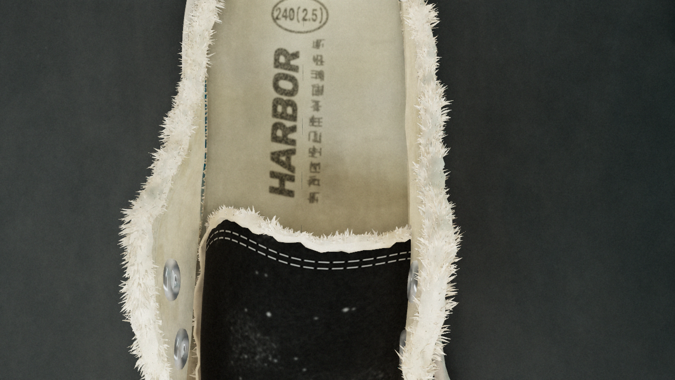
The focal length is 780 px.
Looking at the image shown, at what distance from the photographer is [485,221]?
27.6 cm

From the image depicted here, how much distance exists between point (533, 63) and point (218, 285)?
0.14 meters

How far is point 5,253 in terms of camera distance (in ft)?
0.90

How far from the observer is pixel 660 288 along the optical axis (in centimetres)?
27.7

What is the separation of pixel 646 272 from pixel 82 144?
0.20m

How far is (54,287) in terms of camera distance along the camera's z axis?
27.3 centimetres

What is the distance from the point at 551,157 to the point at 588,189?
0.68 inches

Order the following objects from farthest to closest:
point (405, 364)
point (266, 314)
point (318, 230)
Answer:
point (318, 230) → point (266, 314) → point (405, 364)

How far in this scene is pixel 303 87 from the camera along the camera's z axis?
249 millimetres

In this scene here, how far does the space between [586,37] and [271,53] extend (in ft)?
0.37

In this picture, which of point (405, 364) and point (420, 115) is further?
point (420, 115)

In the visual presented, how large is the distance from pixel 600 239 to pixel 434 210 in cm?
12.3

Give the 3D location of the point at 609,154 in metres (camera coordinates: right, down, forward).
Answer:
(0.097, -0.013, 0.277)

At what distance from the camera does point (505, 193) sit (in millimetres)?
276

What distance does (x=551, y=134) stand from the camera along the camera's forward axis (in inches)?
10.89

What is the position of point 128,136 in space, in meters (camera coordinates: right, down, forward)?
(-0.074, -0.019, 0.274)

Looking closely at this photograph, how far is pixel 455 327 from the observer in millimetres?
275

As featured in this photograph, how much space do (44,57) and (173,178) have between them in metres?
0.11

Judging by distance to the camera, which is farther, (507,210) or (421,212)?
(507,210)

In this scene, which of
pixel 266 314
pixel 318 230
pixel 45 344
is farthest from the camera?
pixel 45 344

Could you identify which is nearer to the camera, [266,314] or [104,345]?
[266,314]

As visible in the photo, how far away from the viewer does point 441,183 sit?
0.606ft

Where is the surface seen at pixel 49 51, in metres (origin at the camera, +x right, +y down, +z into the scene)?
(-0.102, -0.049, 0.274)
